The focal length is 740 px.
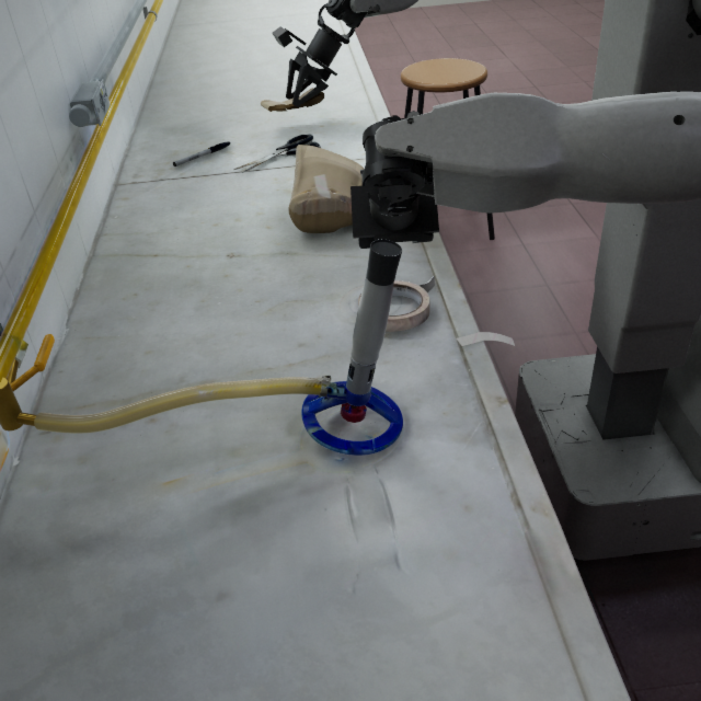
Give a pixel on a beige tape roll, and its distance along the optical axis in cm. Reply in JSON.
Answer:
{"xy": [416, 291], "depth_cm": 102.3}

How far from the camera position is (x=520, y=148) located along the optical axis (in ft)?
2.300

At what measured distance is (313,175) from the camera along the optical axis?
1.208m

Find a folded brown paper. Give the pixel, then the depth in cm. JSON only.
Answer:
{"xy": [272, 107], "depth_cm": 155.7}

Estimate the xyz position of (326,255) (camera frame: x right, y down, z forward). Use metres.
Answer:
(-0.037, -0.148, 1.154)

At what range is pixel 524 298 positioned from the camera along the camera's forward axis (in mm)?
2629

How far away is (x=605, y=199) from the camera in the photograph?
731 millimetres

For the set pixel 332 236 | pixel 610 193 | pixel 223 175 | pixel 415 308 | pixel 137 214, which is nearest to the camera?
pixel 610 193

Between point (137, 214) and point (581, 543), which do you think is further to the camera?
point (581, 543)

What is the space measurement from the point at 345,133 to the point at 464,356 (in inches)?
31.36

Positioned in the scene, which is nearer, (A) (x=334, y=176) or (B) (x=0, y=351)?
(B) (x=0, y=351)

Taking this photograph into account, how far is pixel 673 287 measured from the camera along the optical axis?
56.26 inches

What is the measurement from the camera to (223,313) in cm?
104.3

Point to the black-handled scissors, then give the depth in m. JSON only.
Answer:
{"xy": [288, 148], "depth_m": 1.490}

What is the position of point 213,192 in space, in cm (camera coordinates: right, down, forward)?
(-25.4, -29.2, 136.5)

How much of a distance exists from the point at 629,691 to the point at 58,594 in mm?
1249

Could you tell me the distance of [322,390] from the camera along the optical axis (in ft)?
2.634

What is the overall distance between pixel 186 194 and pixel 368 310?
756 mm

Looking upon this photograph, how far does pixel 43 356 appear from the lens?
790 millimetres

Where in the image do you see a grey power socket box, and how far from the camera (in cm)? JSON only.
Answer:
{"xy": [83, 105], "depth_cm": 119.4}

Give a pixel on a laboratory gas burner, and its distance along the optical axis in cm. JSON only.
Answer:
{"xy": [355, 403], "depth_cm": 80.3}

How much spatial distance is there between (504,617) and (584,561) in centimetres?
121.1

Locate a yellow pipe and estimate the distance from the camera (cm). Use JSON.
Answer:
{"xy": [14, 329], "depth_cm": 81.5}
